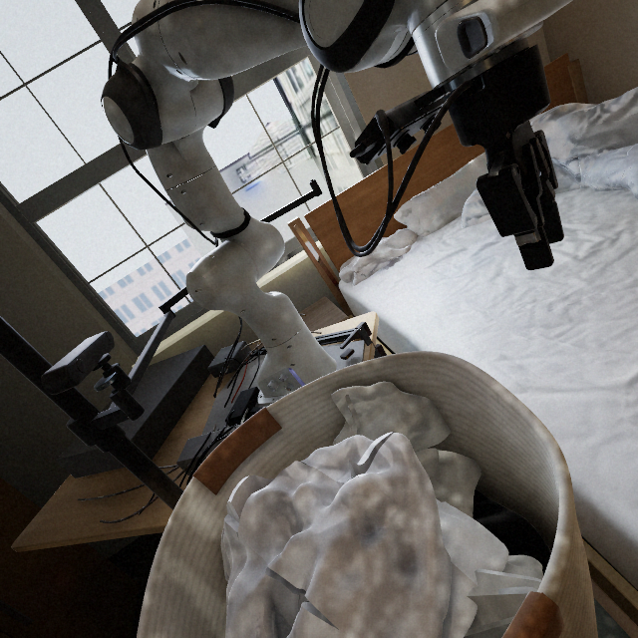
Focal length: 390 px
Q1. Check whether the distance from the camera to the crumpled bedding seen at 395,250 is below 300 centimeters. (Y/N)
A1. Y

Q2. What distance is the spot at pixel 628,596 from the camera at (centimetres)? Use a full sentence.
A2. From the lens, the spot at pixel 628,596 is about 59.1 centimeters away.

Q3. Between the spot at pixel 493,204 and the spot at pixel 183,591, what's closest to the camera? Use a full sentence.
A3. Between the spot at pixel 493,204 and the spot at pixel 183,591, the one that comes first in depth is the spot at pixel 493,204.

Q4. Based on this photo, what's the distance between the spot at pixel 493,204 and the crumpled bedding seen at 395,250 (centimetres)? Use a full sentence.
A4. Going straight from the spot at pixel 493,204 to the crumpled bedding seen at 395,250 covers 139.7 centimeters.

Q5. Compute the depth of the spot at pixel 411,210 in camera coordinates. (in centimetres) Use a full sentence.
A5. The spot at pixel 411,210 appears at a camera distance of 170.6 centimeters.

